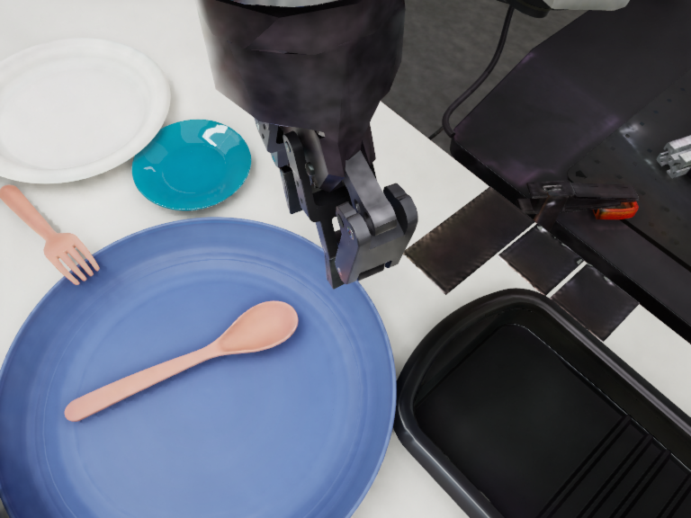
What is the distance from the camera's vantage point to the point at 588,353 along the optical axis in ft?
1.33

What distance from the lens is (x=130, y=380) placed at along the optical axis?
391 mm

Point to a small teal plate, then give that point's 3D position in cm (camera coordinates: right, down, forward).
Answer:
(180, 183), at (-13.9, -6.4, 49.7)

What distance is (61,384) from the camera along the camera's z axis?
1.301ft

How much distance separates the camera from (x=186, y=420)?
0.39 m

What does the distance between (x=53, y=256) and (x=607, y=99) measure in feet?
1.83

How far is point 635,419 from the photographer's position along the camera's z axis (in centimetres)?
40.7

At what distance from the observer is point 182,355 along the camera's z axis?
16.14 inches

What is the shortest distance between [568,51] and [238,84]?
57.4cm

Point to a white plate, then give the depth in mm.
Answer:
(102,108), 538 mm

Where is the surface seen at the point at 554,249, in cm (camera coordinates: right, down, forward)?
(17.0, -0.8, 48.1)

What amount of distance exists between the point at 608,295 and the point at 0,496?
432mm

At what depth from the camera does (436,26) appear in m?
1.82

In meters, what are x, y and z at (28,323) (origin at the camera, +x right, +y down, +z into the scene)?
(-0.208, 0.042, 0.389)

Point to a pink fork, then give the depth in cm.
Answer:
[16, 200], 47.2 cm

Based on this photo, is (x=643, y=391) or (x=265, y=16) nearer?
(x=265, y=16)

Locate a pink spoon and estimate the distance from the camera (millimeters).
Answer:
(264, 324), 419 millimeters

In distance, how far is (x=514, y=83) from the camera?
640 millimetres

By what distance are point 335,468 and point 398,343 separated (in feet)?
0.34

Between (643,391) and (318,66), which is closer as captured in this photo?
(318,66)

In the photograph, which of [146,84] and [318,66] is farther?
[146,84]
